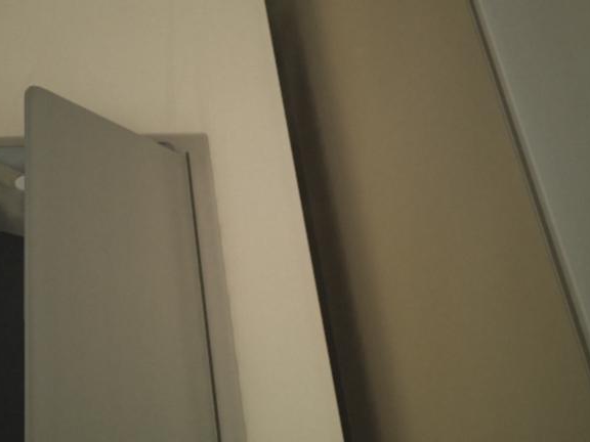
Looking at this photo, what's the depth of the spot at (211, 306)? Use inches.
Depth: 36.9 inches.
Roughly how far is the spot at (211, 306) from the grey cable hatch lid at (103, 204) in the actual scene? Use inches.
Approximately 3.2 inches.
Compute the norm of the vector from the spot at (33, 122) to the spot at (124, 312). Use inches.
It comes to 5.2 inches.
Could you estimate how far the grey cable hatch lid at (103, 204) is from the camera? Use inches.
I'd estimate 37.2 inches.
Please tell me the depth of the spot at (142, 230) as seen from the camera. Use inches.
Its depth is about 37.4 inches.
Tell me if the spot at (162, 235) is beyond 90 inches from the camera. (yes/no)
no
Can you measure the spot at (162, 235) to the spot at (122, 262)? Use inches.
Just about 1.8 inches.
